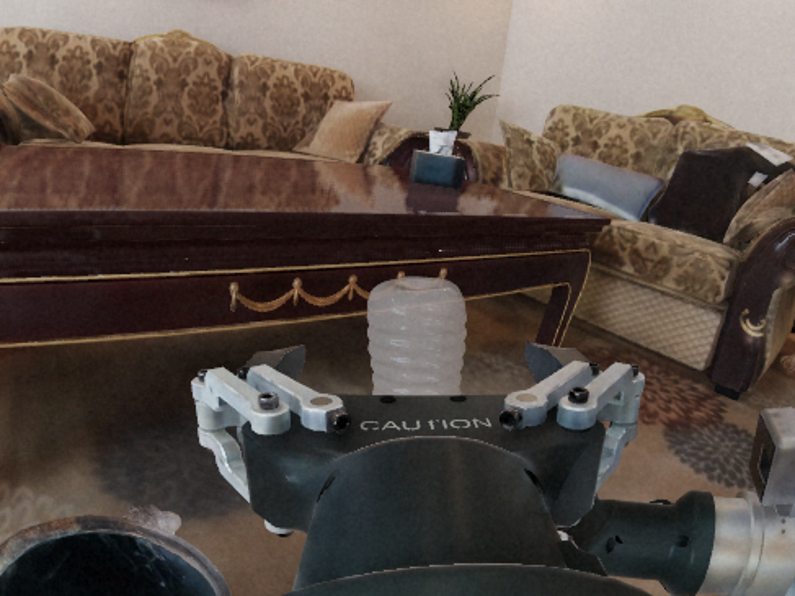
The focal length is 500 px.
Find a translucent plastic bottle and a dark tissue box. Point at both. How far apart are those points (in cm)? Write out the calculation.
Translucent plastic bottle: at (402, 351), depth ≈ 25.6 cm
Dark tissue box: at (433, 167), depth ≈ 142.5 cm
Offset in the image plane ≈ 27.2 cm
Depth offset = 142.5 - 25.6 = 116.9 cm
Straight-line distance = sqrt(offset in the image plane^2 + depth offset^2) = sqrt(27.2^2 + 116.9^2) = 120.0 cm
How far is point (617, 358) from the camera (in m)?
1.673
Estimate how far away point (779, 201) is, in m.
1.416
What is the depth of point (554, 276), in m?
1.314
